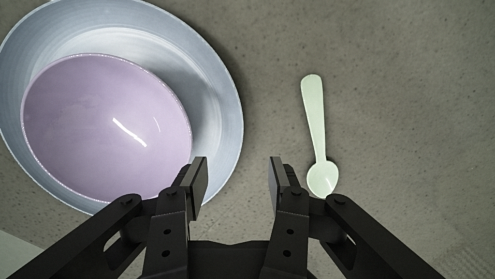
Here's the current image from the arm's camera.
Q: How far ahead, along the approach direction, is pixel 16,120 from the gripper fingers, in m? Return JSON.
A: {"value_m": 0.086}
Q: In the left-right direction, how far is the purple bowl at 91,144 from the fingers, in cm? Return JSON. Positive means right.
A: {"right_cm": -15.3}
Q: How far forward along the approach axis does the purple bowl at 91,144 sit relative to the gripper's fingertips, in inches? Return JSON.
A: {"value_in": 3.2}
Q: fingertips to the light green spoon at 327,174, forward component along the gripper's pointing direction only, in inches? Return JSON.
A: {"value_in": 4.8}
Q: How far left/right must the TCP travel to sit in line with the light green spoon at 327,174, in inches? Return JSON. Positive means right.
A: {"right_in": 4.3}
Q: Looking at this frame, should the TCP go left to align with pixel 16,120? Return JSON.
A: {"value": true}
